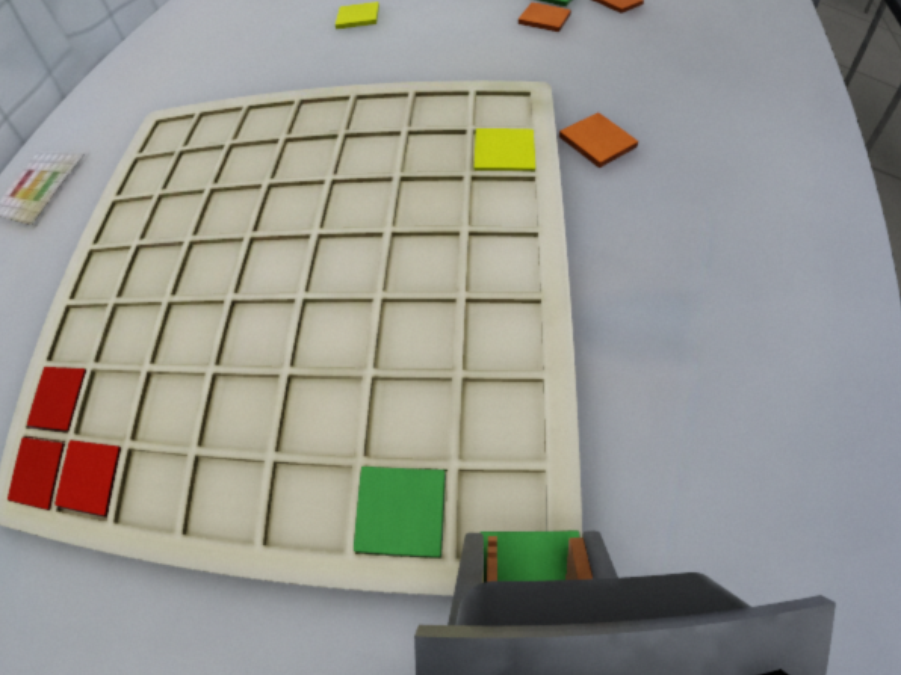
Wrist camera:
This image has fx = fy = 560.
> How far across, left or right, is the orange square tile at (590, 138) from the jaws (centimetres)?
right 3.3
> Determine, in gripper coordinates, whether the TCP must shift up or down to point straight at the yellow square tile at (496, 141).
up
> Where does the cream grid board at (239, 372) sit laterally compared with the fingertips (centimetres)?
left 9.3
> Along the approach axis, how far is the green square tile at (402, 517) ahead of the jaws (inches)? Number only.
1.1
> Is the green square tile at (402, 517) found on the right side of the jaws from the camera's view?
No.
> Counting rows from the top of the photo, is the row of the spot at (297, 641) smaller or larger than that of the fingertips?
Larger.
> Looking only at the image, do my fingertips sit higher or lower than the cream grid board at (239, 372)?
Lower.
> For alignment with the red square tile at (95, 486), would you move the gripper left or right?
left
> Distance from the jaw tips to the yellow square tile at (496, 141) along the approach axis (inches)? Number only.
5.3
